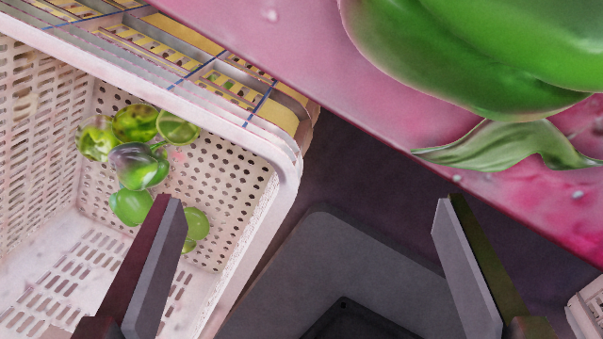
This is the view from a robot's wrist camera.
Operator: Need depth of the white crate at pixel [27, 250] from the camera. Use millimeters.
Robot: Approximately 647 mm.
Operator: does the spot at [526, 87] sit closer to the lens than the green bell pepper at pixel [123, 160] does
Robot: Yes
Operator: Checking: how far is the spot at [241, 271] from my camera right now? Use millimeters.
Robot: Around 367 mm.
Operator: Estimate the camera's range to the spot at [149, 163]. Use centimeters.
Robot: Its depth is about 60 cm.
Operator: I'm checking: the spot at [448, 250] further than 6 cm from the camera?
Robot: Yes
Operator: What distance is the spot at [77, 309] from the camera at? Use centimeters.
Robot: 63 cm, roughly.
